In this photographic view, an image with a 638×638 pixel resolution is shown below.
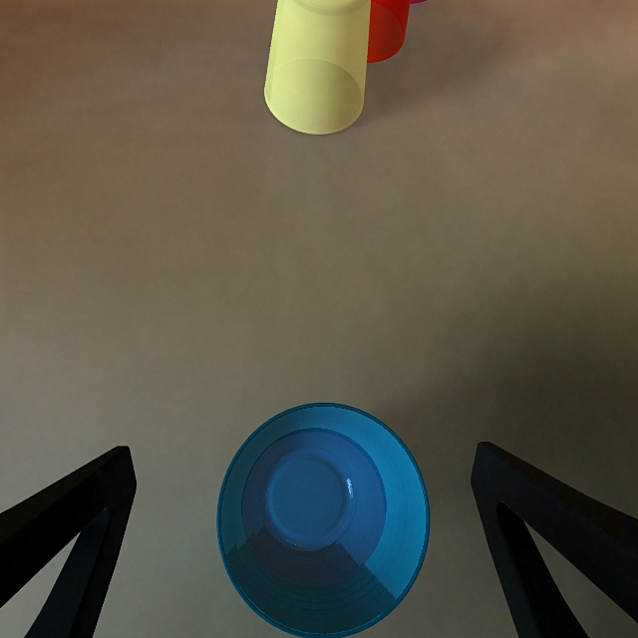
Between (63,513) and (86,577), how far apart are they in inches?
0.83

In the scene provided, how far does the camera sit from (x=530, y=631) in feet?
0.287

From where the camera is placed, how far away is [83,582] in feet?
0.291

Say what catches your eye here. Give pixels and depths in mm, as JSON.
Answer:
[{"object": "blue plastic cup", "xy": [343, 484], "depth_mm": 197}, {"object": "yellow plastic cup", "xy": [328, 68], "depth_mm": 273}]

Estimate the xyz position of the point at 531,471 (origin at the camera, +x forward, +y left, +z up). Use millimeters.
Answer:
(91, -45, -32)

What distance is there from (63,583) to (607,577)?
10.1 centimetres

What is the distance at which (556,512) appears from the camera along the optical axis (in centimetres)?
7.8

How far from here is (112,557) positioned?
0.098m

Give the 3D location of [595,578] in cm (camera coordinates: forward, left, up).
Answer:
(6.9, -4.5, -4.2)

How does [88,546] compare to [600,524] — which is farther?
[88,546]

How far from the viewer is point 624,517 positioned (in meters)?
0.072

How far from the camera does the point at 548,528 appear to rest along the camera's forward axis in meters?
0.081

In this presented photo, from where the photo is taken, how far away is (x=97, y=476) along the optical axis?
0.090m

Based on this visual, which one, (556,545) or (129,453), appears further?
(129,453)

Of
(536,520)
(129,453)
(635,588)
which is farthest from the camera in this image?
(129,453)

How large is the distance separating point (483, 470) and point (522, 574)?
0.023 meters

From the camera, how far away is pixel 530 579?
9.1cm

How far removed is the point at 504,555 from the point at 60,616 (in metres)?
0.094
